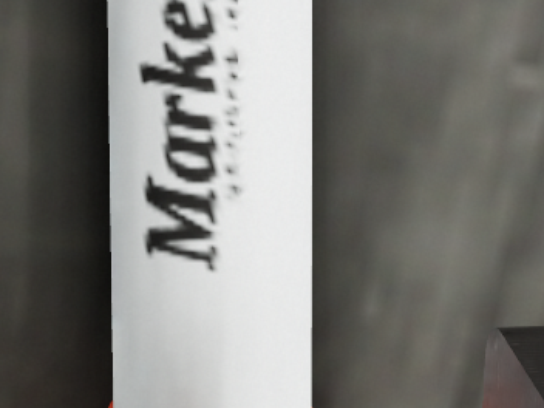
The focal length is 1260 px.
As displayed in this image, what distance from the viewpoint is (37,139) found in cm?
13.9

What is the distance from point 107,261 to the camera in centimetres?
14.3

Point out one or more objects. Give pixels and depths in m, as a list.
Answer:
- marker [197, 374]: 0.128 m

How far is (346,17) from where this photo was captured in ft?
0.449

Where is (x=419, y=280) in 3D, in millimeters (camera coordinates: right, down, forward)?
(17, 9, 145)

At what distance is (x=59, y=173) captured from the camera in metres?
0.140

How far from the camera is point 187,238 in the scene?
125mm

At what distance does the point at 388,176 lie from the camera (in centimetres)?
14.2

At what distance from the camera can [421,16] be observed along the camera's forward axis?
13.7 centimetres

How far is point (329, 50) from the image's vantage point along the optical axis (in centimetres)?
13.8

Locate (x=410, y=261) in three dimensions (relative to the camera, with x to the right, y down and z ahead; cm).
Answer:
(1.6, 0.7, 14.5)

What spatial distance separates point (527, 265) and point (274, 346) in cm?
3.4
